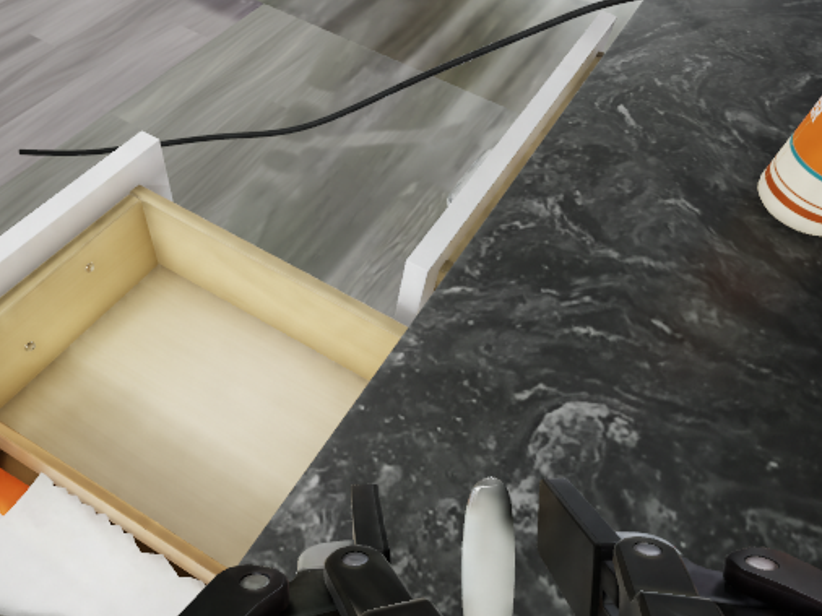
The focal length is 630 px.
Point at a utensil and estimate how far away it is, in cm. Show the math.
Pixel: (480, 548)
Edges: (461, 572), (514, 572)
Span in pixels = 514 - 461 = 53 px
Physical span ≈ 1.4 cm
Distance from the camera = focal length × physical span / span in pixels = 630 × 1.4 / 53 = 16.6 cm
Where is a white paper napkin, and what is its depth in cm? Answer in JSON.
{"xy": [46, 556], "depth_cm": 41.5}
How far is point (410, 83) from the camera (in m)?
0.717
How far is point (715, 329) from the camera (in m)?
0.389
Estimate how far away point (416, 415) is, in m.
0.338
